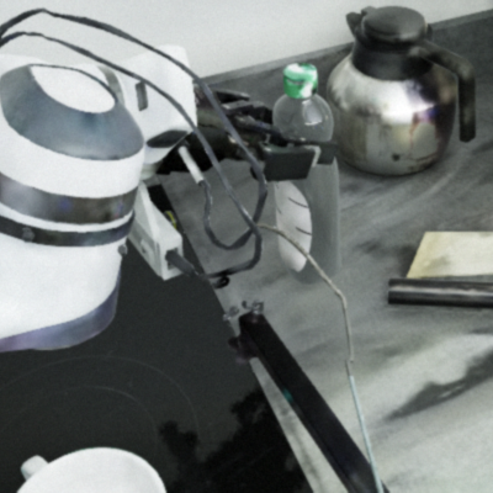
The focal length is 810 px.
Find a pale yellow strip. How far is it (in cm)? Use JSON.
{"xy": [475, 255], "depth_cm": 94.0}
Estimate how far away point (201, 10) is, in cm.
100.6
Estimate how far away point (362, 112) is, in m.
1.004
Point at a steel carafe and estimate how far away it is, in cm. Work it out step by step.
Pixel: (408, 123)
Endpoints: (401, 6), (401, 176)
Size in pixels = 176 − 6 = 170 px
Physical size ≈ 21.2 cm
Depth = focal length × physical size / size in pixels = 810 × 21.2 / 170 = 101.0 cm
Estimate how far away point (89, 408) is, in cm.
78.8
